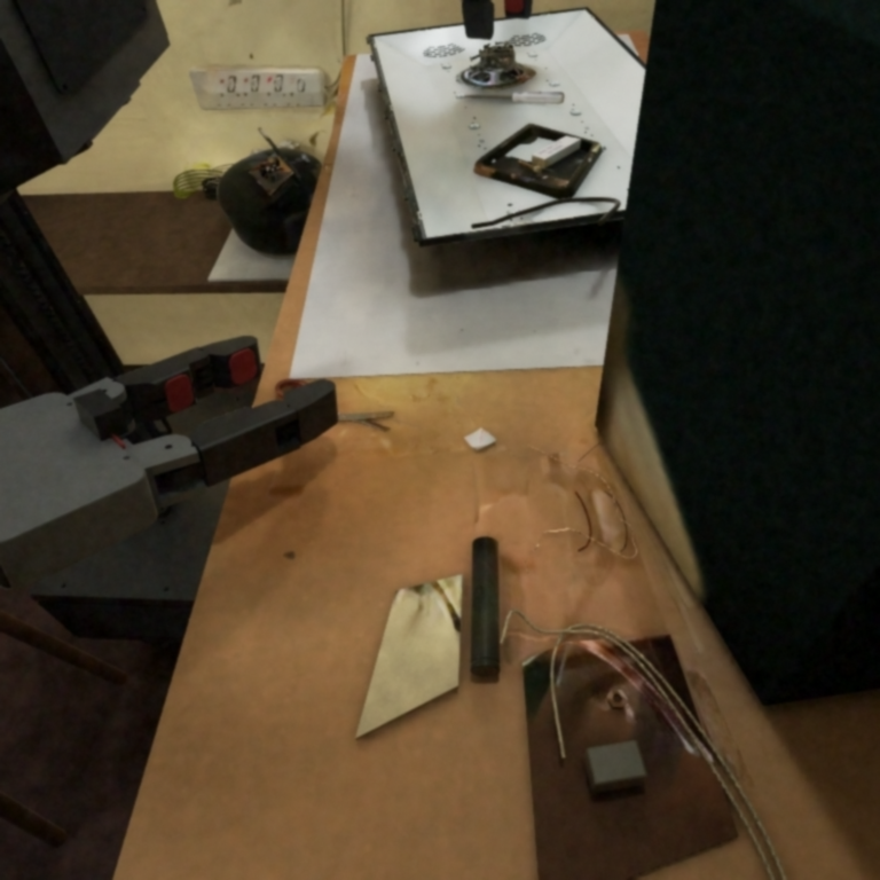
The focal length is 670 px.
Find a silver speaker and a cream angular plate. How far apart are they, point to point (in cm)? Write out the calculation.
Silver speaker: at (509, 72), depth ≈ 112.9 cm
Cream angular plate: at (413, 629), depth ≈ 53.9 cm
Difference across the image ≈ 78.4 cm
Depth difference = 112.9 - 53.9 = 59.0 cm
Distance = sqrt(difference across the image^2 + depth difference^2) = sqrt(78.4^2 + 59.0^2) = 98.1 cm
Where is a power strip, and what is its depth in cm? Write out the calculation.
Pixel: (280, 91)
Edge pixels: (193, 87), (324, 87)
Size in pixels = 324 - 193 = 131 px
Physical size ≈ 30.0 cm
Distance = focal length * physical size / size in pixels = 670 * 30.0 / 131 = 153.4 cm
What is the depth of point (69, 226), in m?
1.658
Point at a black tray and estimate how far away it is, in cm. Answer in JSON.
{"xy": [552, 181], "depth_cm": 88.9}
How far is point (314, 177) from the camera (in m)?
1.443
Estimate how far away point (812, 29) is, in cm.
28.5
